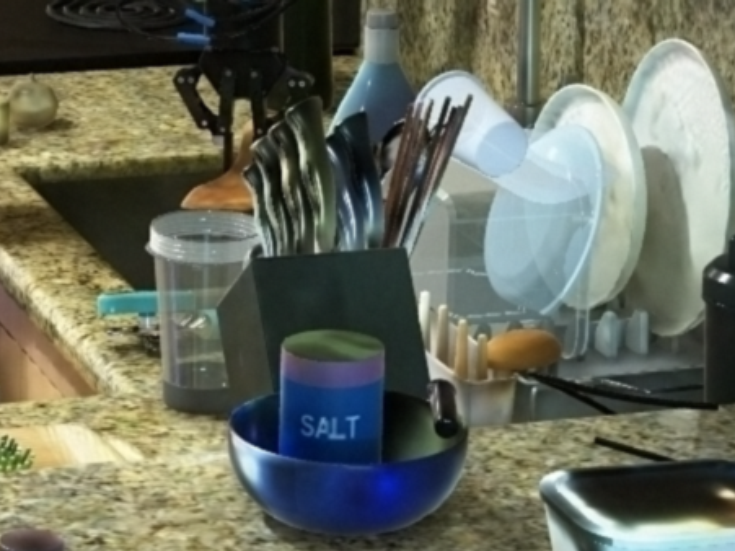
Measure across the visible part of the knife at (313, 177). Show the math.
Actual span ≈ 12.5 cm
Endpoints: (302, 101), (325, 252)
Span in pixels = sqrt((325 - 302)^2 + (252 - 101)^2) = 153 px
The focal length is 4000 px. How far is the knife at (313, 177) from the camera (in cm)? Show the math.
Depth = focal length * actual span / span in pixels = 4000 * 12.5 / 153 = 326.8 cm
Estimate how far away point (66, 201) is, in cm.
417.4
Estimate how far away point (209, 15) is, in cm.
378.3
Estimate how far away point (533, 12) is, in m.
3.992
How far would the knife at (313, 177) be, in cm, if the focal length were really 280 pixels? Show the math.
Depth = focal length * actual span / span in pixels = 280 * 12.5 / 153 = 22.9 cm
